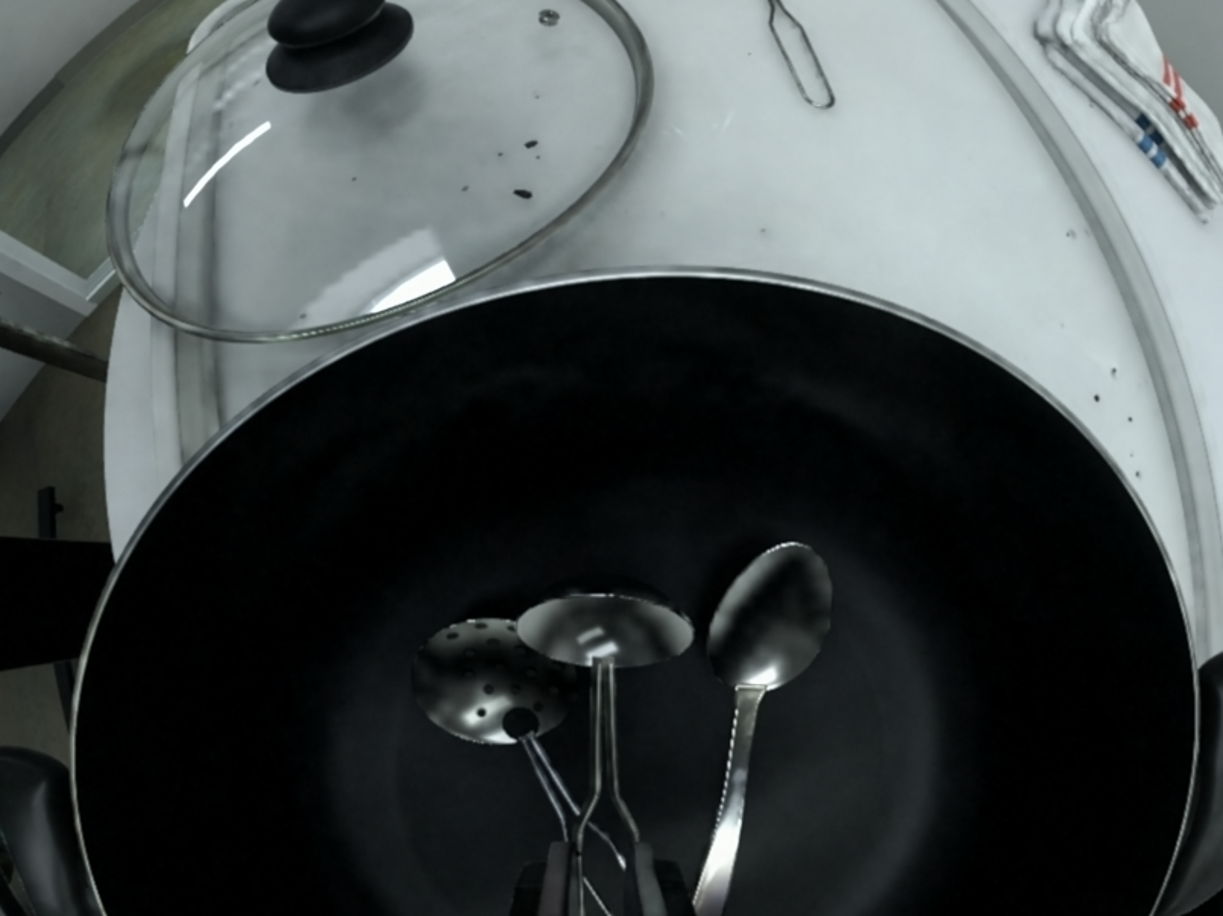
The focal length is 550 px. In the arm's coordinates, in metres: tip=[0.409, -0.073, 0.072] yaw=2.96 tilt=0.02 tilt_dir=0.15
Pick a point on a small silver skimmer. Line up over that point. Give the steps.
Small silver skimmer: pixel (492, 674)
Where the gripper would land: (603, 809)
Error right in the picture ≈ -0.033 m
Error up in the picture ≈ 0.048 m
Picture right, in the arm's axes = (cos(yaw), sin(yaw)) = (cos(2.96), sin(2.96)) = (-0.984, 0.181)
Picture up, in the arm's axes = (-sin(yaw), cos(yaw)) = (-0.181, -0.984)
Move = error right * picture right + error up * picture up = -0.033 * (-0.984, 0.181) + 0.048 * (-0.181, -0.984) = (0.024, -0.053) m
Target = tip + move = (0.409, -0.073) + (0.024, -0.053) = (0.433, -0.126) m
Length of the move = sqrt(0.024^2 + (-0.053)^2) = 0.058 m
Lined up already (within 0.02 m)? 0.058 >= 0.02, so no
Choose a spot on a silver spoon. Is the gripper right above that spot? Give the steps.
Silver spoon: pixel (774, 610)
Where the gripper would land: (603, 809)
Error right in the picture ≈ 0.050 m
Error up in the picture ≈ 0.067 m
Picture right, in the arm's axes = (cos(yaw), sin(yaw)) = (cos(2.96), sin(2.96)) = (-0.984, 0.181)
Picture up, in the arm's axes = (-sin(yaw), cos(yaw)) = (-0.181, -0.984)
Move = error right * picture right + error up * picture up = 0.050 * (-0.984, 0.181) + 0.067 * (-0.181, -0.984) = (-0.061, -0.057) m
Target = tip + move = (0.409, -0.073) + (-0.061, -0.057) = (0.348, -0.130) m
Length of the move = sqrt((-0.061)^2 + (-0.057)^2) = 0.083 m
Lined up (within 0.02 m)? 0.083 >= 0.02, so no
